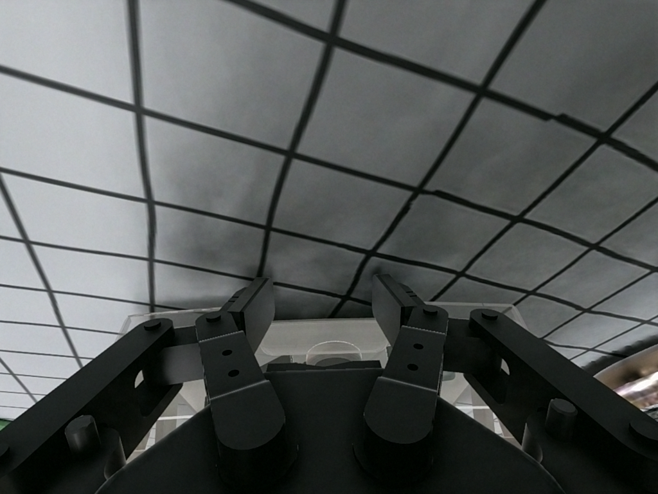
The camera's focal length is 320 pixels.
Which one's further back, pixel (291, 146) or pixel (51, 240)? Pixel (51, 240)
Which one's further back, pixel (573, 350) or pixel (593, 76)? Pixel (573, 350)
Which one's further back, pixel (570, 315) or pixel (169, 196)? Pixel (570, 315)
